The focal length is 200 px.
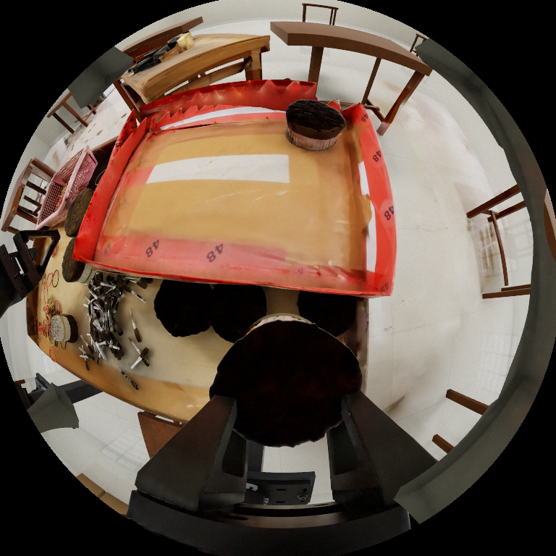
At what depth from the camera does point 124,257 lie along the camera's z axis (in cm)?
17.0

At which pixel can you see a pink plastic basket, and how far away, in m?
(69,202), 0.196 m

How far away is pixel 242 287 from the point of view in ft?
0.578

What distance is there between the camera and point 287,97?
17.9 centimetres

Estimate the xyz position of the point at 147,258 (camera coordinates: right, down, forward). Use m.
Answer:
(-0.135, -0.020, 0.171)

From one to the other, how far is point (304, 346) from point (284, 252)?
122 mm

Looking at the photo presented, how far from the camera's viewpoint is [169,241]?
17.5cm

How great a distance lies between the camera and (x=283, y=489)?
168 mm

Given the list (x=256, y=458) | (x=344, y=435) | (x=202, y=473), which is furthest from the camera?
(x=256, y=458)

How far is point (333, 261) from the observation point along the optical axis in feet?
0.572

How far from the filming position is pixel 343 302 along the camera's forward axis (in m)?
0.174

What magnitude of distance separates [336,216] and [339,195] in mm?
25

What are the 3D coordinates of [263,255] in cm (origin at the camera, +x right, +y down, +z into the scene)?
(-1.3, -2.0, 17.4)

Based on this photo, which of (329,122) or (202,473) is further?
(329,122)

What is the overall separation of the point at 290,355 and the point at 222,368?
25 mm

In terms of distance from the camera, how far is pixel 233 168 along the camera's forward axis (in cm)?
19.0

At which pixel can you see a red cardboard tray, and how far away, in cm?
[229, 208], 18.2 cm

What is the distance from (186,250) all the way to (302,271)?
0.368 ft

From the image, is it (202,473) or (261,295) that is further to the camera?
(261,295)
